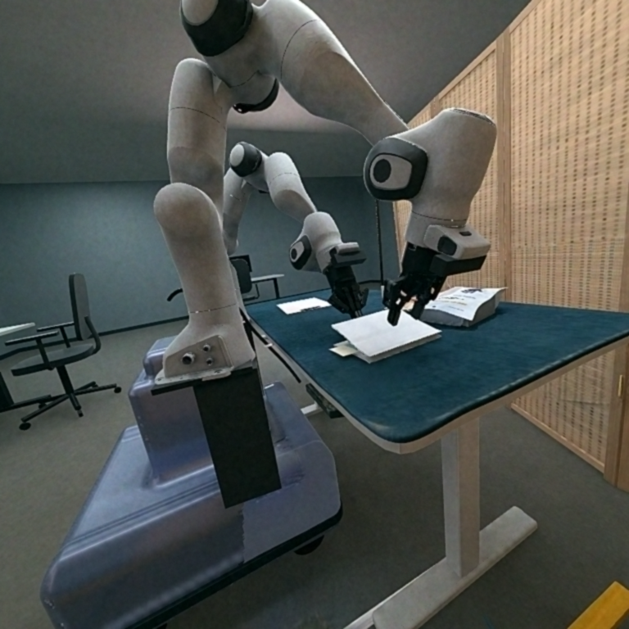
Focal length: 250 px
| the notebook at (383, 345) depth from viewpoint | 54.9 cm |
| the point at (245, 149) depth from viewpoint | 80.8 cm |
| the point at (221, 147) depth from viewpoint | 53.0 cm |
